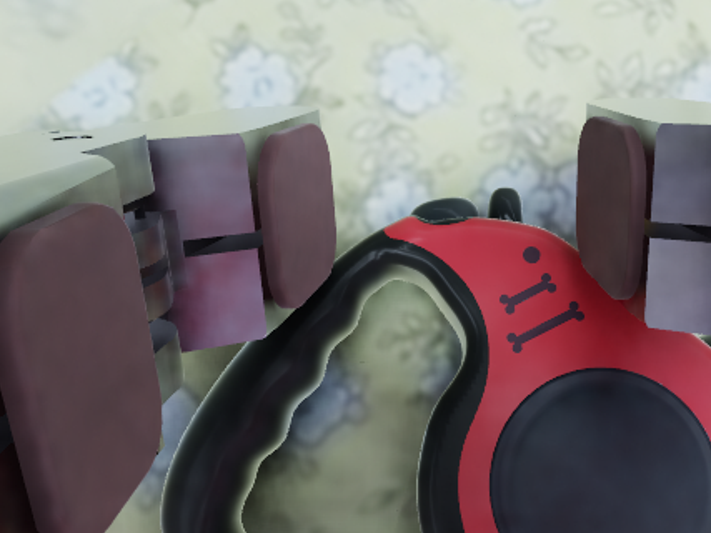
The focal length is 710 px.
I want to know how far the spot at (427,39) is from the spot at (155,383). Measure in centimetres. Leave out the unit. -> 13.0
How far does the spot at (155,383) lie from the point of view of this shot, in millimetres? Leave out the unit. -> 83
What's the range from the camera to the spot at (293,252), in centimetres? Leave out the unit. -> 12.3
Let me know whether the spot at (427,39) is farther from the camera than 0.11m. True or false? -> True
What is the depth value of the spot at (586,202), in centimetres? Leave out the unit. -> 13.1
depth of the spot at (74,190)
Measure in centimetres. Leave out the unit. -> 7.3
